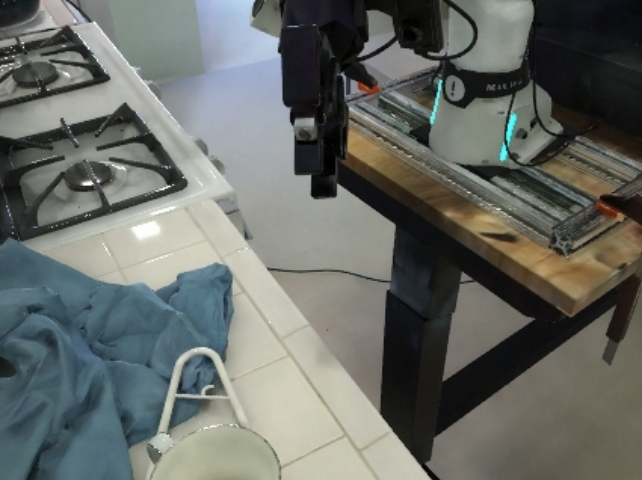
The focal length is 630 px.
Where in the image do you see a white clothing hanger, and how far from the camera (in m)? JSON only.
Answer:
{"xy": [218, 361], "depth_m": 0.614}

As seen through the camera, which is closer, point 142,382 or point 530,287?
point 142,382

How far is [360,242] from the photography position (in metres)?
2.258

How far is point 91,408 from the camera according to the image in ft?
1.875

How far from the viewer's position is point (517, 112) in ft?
2.951

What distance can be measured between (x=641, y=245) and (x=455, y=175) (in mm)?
269

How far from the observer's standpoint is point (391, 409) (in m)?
1.322

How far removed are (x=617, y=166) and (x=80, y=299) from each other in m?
0.757

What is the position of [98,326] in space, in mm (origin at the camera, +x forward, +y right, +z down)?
(664, -230, 90)

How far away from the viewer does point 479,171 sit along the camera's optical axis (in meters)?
0.916

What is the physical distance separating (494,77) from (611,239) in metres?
0.270

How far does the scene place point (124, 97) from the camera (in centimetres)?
112.8

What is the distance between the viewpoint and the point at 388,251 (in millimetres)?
2217

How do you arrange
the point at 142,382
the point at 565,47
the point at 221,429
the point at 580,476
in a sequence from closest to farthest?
1. the point at 221,429
2. the point at 142,382
3. the point at 565,47
4. the point at 580,476

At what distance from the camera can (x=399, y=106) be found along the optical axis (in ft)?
3.567

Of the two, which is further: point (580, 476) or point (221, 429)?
point (580, 476)

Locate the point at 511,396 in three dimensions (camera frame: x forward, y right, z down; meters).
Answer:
(1.724, 0.522, 0.429)

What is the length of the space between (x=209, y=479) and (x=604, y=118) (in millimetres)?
842
